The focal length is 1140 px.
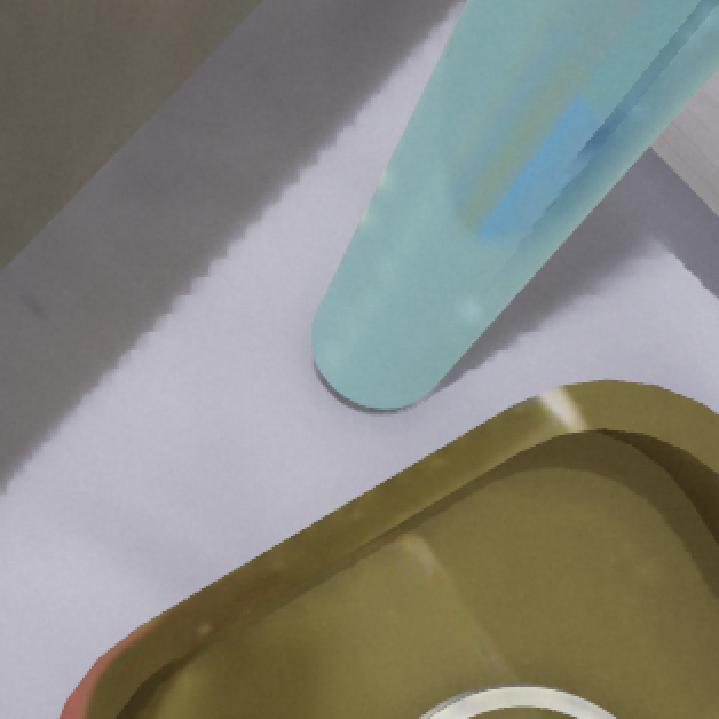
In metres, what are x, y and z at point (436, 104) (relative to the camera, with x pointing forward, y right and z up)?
(0.202, 0.013, 0.044)

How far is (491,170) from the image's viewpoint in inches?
7.75

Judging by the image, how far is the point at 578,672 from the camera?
304 mm

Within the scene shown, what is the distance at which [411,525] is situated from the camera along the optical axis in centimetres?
31.0

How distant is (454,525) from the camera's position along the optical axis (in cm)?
31.0

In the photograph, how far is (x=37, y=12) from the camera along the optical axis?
157mm

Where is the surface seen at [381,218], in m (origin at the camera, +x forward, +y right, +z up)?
(0.239, 0.004, 0.029)

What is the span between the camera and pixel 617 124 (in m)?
0.18

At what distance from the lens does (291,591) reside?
1.000 ft

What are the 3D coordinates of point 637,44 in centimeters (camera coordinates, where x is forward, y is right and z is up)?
(16.0, 3.7, 4.2)

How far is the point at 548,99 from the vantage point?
0.18 m

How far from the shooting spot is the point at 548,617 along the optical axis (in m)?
0.31
